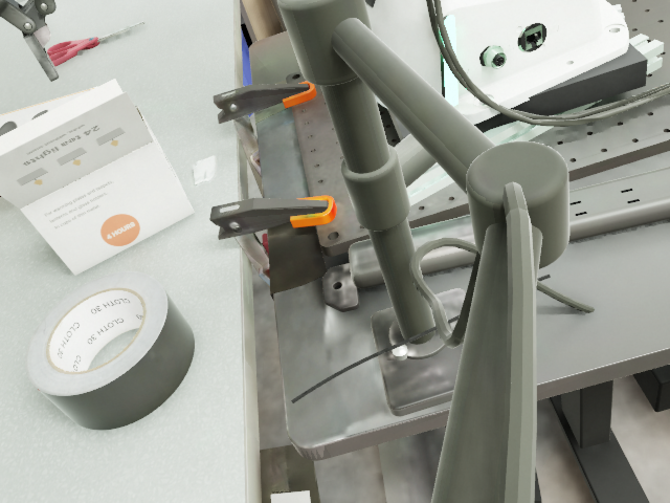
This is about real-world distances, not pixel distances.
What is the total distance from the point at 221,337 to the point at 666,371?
0.878 meters

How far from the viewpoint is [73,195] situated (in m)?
0.572

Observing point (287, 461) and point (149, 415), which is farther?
point (287, 461)

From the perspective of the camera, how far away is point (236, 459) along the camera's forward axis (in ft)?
1.418

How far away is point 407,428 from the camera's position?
0.412 m

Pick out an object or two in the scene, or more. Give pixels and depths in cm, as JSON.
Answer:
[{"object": "red handled scissors", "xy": [63, 48], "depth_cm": 103.0}, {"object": "white box", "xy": [114, 203], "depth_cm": 59.4}]

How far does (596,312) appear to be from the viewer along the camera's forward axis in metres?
0.424

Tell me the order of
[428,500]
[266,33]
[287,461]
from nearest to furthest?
[428,500]
[287,461]
[266,33]

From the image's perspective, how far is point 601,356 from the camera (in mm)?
401

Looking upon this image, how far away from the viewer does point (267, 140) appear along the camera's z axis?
67.6 centimetres

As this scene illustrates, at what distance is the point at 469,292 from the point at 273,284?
333mm

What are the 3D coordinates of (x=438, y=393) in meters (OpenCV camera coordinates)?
(0.065, 0.090, 0.402)

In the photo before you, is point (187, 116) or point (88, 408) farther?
point (187, 116)

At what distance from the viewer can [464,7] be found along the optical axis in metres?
0.475

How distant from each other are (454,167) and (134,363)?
0.334 metres

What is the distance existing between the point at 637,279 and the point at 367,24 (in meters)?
0.275

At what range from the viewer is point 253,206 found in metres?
0.538

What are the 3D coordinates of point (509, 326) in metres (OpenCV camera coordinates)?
(0.033, 0.014, 0.122)
